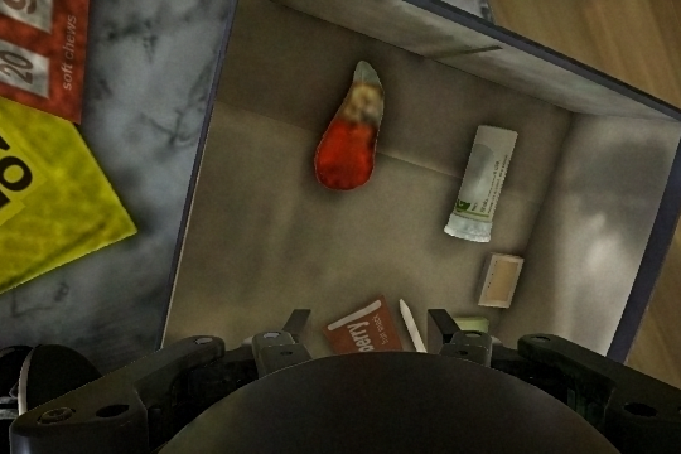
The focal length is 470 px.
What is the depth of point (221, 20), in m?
0.281
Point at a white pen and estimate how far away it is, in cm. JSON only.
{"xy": [414, 329], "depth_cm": 37.0}
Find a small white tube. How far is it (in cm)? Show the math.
Location: (477, 194)
Endpoints: (465, 239), (495, 126)
Size in the image = sqrt((495 - 465)^2 + (239 - 126)^2) = 117 px
True size ≈ 8.1 cm
Depth = focal length * true size / size in the image = 470 * 8.1 / 117 = 32.5 cm
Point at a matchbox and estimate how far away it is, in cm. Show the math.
Location: (505, 284)
Endpoints: (491, 306), (506, 254)
Size in the image = sqrt((506 - 491)^2 + (306 - 254)^2) = 54 px
True size ≈ 4.5 cm
Depth = focal length * true size / size in the image = 470 * 4.5 / 54 = 39.2 cm
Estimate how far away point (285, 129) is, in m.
0.307
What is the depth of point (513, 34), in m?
0.219
